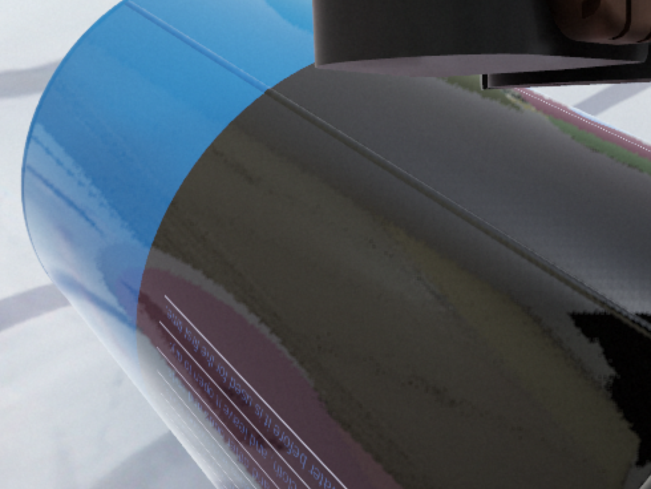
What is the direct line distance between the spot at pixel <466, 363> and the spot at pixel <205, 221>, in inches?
approximately 1.6 in
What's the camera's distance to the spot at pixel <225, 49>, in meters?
approximately 0.133 m
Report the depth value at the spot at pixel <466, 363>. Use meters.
approximately 0.087 m
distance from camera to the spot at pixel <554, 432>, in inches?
approximately 3.2 in
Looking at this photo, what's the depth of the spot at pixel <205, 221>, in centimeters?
approximately 11.6 cm
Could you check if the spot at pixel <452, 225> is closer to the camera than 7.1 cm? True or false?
false
